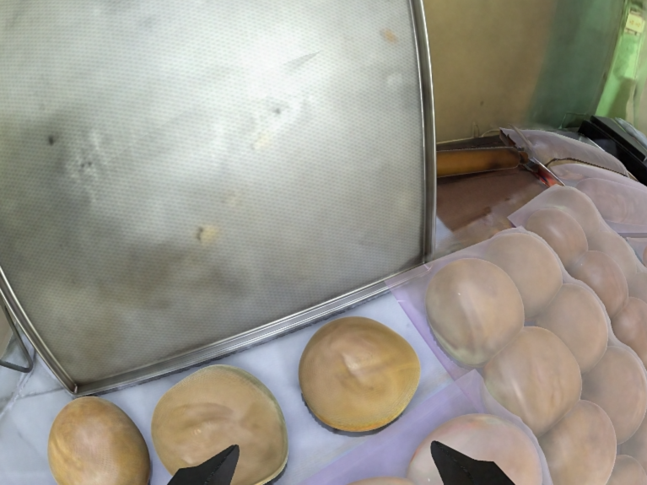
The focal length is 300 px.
Query: Any idea how far the brown wooden rolling pin at 455,160 is from the golden roll at 369,358?
Result: 372mm
Query: How far off is the loaf at 547,152 from whoever took this picture?
Result: 479mm
Query: Which has the larger depth value, the dark wire bowl stand at 11,365 or the spot at 529,198?
Result: the spot at 529,198
Query: Range to the golden roll at 369,358?
Result: 230mm
